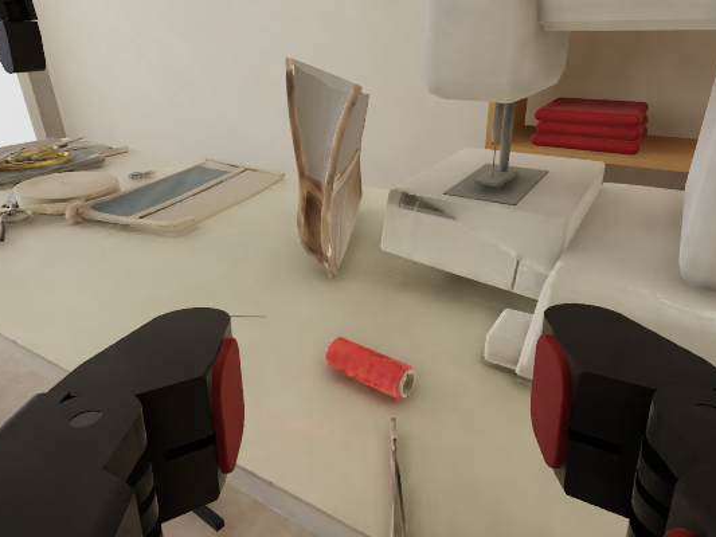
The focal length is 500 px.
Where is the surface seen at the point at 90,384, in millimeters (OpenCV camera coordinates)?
(-64, 28, 120)

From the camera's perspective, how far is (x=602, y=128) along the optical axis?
4.752 feet

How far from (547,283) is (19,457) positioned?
9.32 inches

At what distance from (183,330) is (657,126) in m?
1.931

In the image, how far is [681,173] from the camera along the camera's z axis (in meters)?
1.689

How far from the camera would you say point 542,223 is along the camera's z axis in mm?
300

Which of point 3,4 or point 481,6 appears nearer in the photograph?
point 481,6

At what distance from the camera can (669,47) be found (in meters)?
1.575

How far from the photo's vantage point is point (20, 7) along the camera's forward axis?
1.884 feet

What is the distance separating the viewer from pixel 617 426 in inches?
4.76

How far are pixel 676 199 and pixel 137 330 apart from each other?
15.48 inches

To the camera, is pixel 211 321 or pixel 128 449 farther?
pixel 211 321

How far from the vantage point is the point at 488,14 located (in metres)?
0.278

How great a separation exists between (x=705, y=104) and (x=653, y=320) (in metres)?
1.754

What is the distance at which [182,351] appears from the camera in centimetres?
13.6

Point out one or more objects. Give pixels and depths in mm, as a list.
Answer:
- tweezers [395,462]: 213 mm
- red thread spool [400,380]: 252 mm
- gold handled scissors [45,156]: 692 mm

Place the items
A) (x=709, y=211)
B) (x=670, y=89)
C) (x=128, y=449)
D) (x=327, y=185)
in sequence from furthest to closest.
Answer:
(x=670, y=89) → (x=327, y=185) → (x=709, y=211) → (x=128, y=449)

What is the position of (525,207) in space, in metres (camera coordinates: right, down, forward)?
(0.106, -0.038, 0.311)
